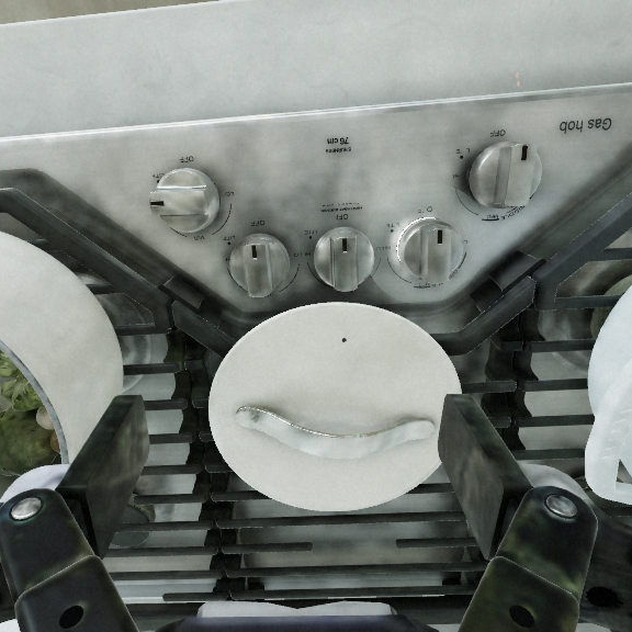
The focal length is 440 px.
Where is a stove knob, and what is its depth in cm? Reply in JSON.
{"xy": [424, 257], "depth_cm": 30.4}
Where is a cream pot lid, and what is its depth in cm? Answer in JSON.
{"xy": [290, 402], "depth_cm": 34.2}
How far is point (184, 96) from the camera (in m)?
0.31
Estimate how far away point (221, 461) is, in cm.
39.2
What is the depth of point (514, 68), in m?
0.29
